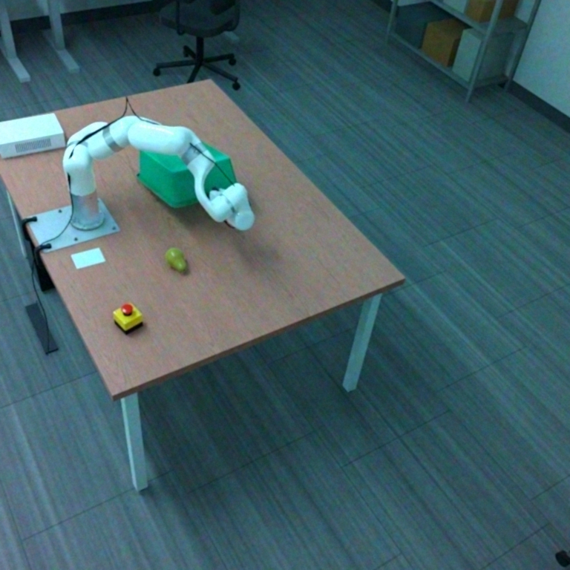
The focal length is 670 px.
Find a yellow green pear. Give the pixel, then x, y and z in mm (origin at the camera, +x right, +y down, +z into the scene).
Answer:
(174,254), at (-392, -110, 2368)

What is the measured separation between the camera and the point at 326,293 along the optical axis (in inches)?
93.92

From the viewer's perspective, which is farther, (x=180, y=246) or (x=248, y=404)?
(x=248, y=404)

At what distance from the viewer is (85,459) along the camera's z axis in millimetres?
2652

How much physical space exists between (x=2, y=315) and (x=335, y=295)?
1.687 metres

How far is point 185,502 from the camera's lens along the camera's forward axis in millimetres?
2565

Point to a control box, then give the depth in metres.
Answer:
(14, 134), 2.766 metres

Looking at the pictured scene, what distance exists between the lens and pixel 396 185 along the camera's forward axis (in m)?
4.144

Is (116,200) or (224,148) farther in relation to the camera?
(224,148)

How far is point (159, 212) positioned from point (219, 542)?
1.274 m

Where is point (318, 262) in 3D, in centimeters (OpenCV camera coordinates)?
(12.7, -8.5, 249.8)

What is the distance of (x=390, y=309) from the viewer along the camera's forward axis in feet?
11.109

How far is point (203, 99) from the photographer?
10.634 feet

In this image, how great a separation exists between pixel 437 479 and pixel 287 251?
44.57 inches

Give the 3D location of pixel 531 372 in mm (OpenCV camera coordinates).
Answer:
(1179, 417, 3180)

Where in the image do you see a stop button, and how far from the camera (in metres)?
[124, 322], 2.130 metres

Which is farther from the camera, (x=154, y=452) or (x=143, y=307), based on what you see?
(x=154, y=452)

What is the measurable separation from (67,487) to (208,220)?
1.164 metres

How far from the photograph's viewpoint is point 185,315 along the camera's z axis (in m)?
2.254

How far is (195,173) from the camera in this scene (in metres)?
2.225
